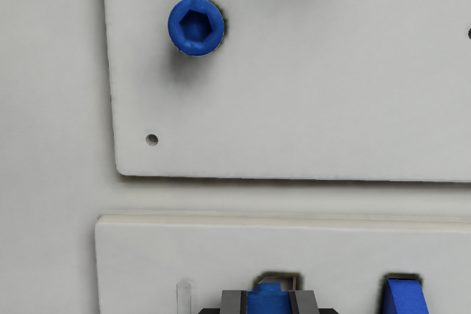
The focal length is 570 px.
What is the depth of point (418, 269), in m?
0.17
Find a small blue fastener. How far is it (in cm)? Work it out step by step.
Location: (195, 33)
Edge pixels: (167, 26), (224, 26)
Size in pixels = 224 − 167 = 57 px
Actual size ≈ 1.3 cm
Depth = focal length × actual size ÷ size in pixels = 570 × 1.3 ÷ 57 = 13.0 cm
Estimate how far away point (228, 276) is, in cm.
17.1
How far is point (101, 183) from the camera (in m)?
0.17
